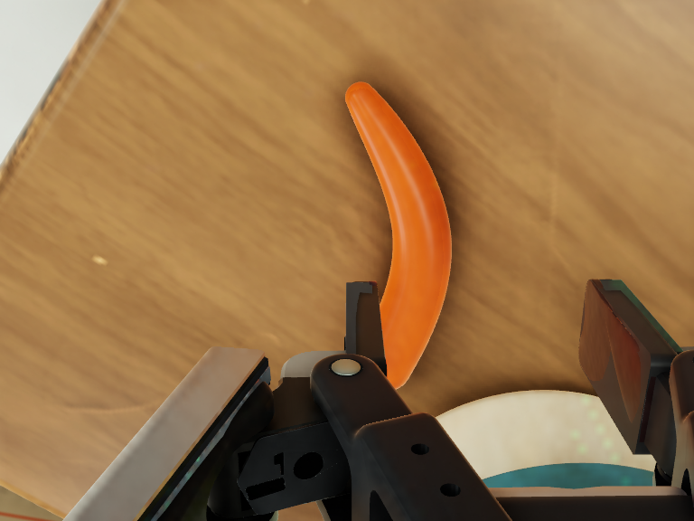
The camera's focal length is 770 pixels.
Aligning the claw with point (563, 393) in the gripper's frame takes 0.03 meters right and 0.04 meters down.
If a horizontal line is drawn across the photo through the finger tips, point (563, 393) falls below it.
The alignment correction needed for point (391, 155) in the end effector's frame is 0.02 meters left and 0.03 meters up.
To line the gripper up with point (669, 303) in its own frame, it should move 0.06 meters right and 0.02 meters down.
